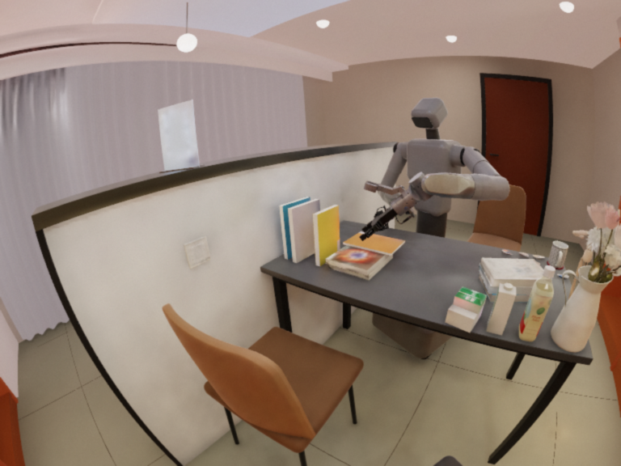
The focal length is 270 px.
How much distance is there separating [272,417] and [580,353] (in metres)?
0.843

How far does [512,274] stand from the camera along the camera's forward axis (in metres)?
0.704

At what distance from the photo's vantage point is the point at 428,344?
4.311 ft

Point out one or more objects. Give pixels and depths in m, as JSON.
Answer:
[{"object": "brown chair", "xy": [281, 404], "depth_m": 0.518}, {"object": "orange book", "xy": [389, 247], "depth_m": 1.034}, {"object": "clear juice bottle", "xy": [534, 323], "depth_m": 0.506}, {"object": "white pitcher vase", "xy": [572, 332], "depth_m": 0.438}]

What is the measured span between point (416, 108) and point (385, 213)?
648mm

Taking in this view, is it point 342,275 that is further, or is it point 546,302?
point 342,275

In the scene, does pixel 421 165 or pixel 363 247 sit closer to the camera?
pixel 363 247

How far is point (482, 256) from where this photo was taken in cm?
101.8

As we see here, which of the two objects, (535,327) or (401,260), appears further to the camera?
(401,260)

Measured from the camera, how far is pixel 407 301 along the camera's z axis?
79.4 cm

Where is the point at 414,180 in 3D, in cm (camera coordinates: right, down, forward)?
(32.5, -16.3, 80.4)

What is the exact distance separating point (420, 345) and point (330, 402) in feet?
2.639

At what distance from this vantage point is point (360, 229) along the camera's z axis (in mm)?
1420

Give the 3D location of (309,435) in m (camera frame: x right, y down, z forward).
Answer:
(-0.003, 0.567, 0.620)

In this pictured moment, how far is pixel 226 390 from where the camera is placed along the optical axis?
0.582m

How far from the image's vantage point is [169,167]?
82.0 centimetres

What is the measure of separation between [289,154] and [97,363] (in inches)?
40.59

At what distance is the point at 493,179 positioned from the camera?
797 millimetres
